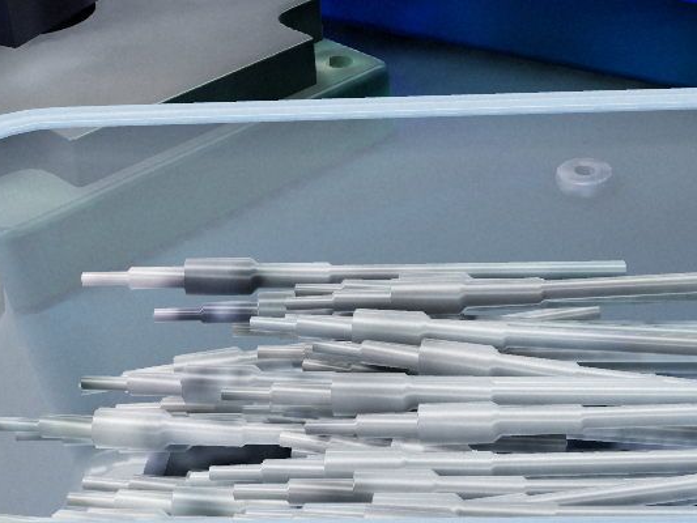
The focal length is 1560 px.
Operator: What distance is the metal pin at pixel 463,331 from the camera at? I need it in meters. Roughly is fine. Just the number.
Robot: 0.27
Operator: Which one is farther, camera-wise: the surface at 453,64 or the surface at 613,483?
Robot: surface at 453,64
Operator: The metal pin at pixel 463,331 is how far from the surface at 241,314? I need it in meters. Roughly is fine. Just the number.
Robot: 0.04
